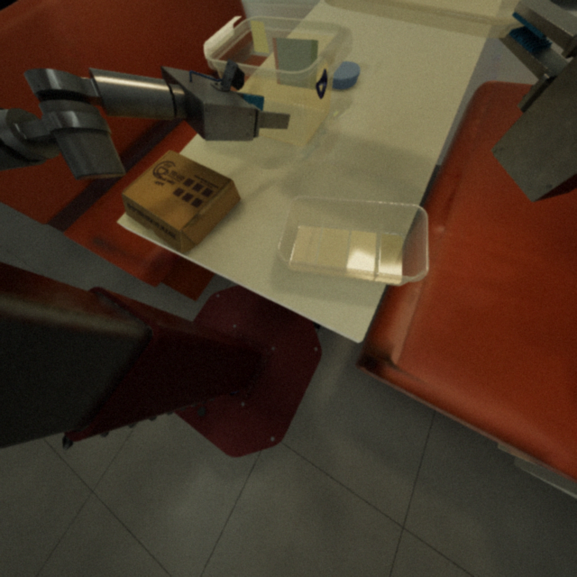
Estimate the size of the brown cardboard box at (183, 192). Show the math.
Real span ≈ 17.9 cm
Opposite edges: (149, 229), (207, 167)
Span in pixels = √((207 - 149)² + (229 - 167)²) = 85 px
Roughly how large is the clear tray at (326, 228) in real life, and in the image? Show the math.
Real span ≈ 23.3 cm
Opposite edges: (280, 234), (428, 246)
Span in pixels = √((428 - 280)² + (246 - 234)²) = 148 px
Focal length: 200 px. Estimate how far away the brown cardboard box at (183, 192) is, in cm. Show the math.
Distance = focal length × real span / span in pixels = 200 × 17.9 / 85 = 42.1 cm
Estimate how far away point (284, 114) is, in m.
0.368
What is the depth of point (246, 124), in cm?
31.6
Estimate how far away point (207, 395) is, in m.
0.444
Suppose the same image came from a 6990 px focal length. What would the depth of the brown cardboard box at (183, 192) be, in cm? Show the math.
Distance = focal length × real span / span in pixels = 6990 × 17.9 / 85 = 1472.0 cm
